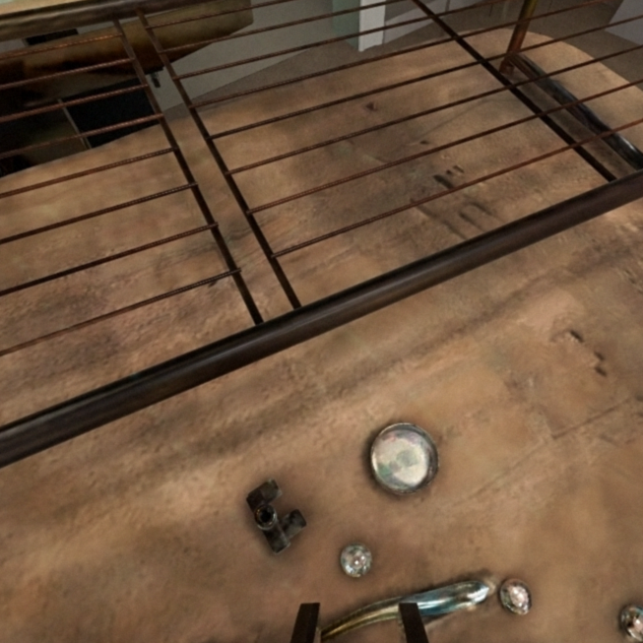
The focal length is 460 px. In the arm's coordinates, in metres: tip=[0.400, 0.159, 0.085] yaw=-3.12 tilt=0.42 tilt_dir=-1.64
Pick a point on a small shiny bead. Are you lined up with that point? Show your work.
Small shiny bead: at (359, 559)
Going straight down, the gripper lands at: (350, 617)
Gap right in the image ≈ 0.006 m
Gap up in the image ≈ 0.028 m
Image right, in the arm's axes = (cos(yaw), sin(yaw)) = (cos(-3.12), sin(-3.12)) = (-1.000, -0.022)
Image up, in the arm's axes = (-sin(yaw), cos(yaw)) = (0.022, -1.000)
Move = gap right * image right + gap up * image up = 0.006 * (-1.000, -0.022) + 0.028 * (0.022, -1.000) = (-0.005, -0.028) m
Goal = tip + move = (0.400, 0.159) + (-0.005, -0.028) = (0.395, 0.131) m
Length of the move = sqrt((-0.005)^2 + (-0.028)^2) = 0.028 m
Lined up (within 0.02 m)? 0.028 >= 0.02, so no
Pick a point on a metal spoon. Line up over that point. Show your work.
Metal spoon: at (361, 616)
Going straight down, the gripper lands at: (350, 617)
Gap right in the image ≈ 0.006 m
Gap up in the image ≈ 0.000 m
Image right, in the arm's axes = (cos(yaw), sin(yaw)) = (cos(-3.12), sin(-3.12)) = (-1.000, -0.022)
Image up, in the arm's axes = (-sin(yaw), cos(yaw)) = (0.022, -1.000)
Move = gap right * image right + gap up * image up = 0.006 * (-1.000, -0.022) + 0.000 * (0.022, -1.000) = (-0.006, 0.000) m
Goal = tip + move = (0.400, 0.159) + (-0.006, 0.000) = (0.394, 0.159) m
Length of the move = sqrt((-0.006)^2 + 0.000^2) = 0.006 m
Lined up to begin with (within 0.02 m)? 0.006 < 0.02, so yes
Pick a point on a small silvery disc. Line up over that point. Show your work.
Small silvery disc: at (398, 465)
Going straight down, the gripper lands at: (350, 617)
Gap right in the image ≈ 0.032 m
Gap up in the image ≈ 0.084 m
Image right, in the arm's axes = (cos(yaw), sin(yaw)) = (cos(-3.12), sin(-3.12)) = (-1.000, -0.022)
Image up, in the arm's axes = (-sin(yaw), cos(yaw)) = (0.022, -1.000)
Move = gap right * image right + gap up * image up = 0.032 * (-1.000, -0.022) + 0.084 * (0.022, -1.000) = (-0.030, -0.085) m
Goal = tip + move = (0.400, 0.159) + (-0.030, -0.085) = (0.370, 0.074) m
Length of the move = sqrt((-0.030)^2 + (-0.085)^2) = 0.090 m
Lined up to begin with (within 0.02 m)? 0.090 >= 0.02, so no
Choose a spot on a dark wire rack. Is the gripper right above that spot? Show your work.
Dark wire rack: at (397, 282)
Going straight down, the gripper lands at: (350, 617)
Gap right in the image ≈ 0.016 m
Gap up in the image ≈ 0.130 m
Image right, in the arm's axes = (cos(yaw), sin(yaw)) = (cos(-3.12), sin(-3.12)) = (-1.000, -0.022)
Image up, in the arm's axes = (-sin(yaw), cos(yaw)) = (0.022, -1.000)
Move = gap right * image right + gap up * image up = 0.016 * (-1.000, -0.022) + 0.130 * (0.022, -1.000) = (-0.013, -0.130) m
Goal = tip + move = (0.400, 0.159) + (-0.013, -0.130) = (0.387, 0.029) m
Length of the move = sqrt((-0.013)^2 + (-0.130)^2) = 0.131 m
Lined up (within 0.02 m)? 0.131 >= 0.02, so no
